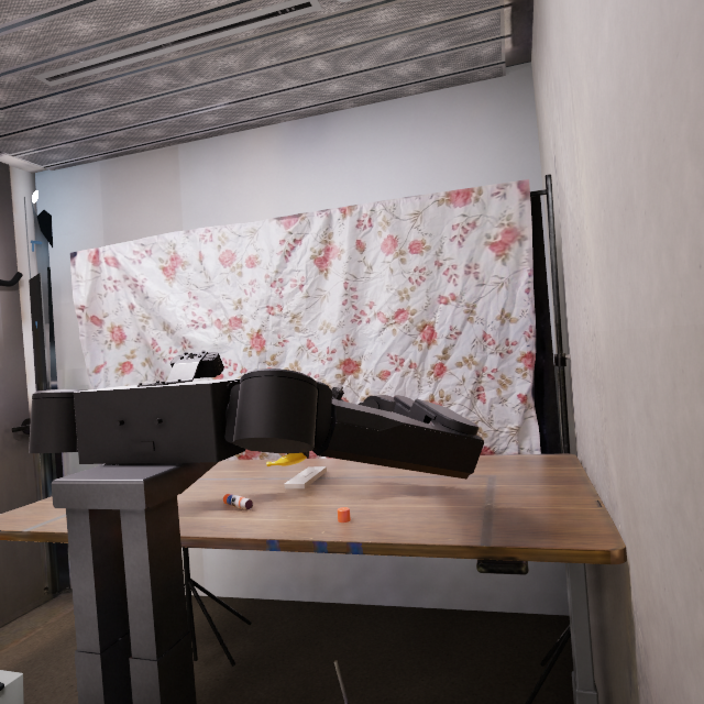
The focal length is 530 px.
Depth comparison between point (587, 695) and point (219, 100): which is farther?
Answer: It would be point (219, 100).
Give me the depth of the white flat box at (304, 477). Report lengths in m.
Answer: I'd say 1.47 m.
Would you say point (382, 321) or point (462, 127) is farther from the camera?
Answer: Point (462, 127), it's more distant.
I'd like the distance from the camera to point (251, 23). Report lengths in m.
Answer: Depth: 1.87 m.
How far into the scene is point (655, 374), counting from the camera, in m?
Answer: I'd say 0.59 m.
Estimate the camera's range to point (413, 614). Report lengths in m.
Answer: About 2.41 m.
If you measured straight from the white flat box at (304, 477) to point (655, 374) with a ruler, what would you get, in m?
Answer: Around 1.05 m.
